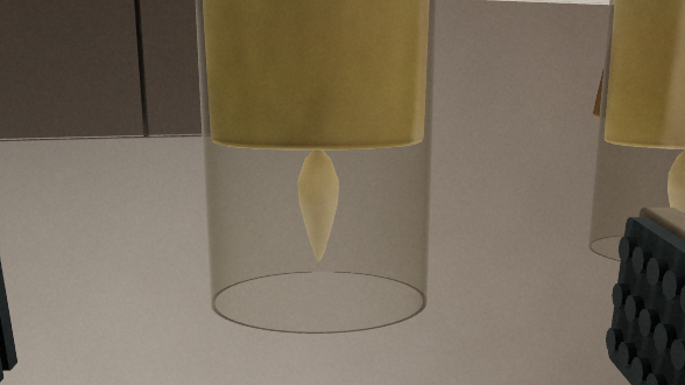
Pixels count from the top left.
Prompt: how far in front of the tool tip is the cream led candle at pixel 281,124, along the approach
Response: 4.4 cm.

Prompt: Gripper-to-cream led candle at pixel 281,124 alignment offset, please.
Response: Left by 0.6 cm and up by 1.3 cm.

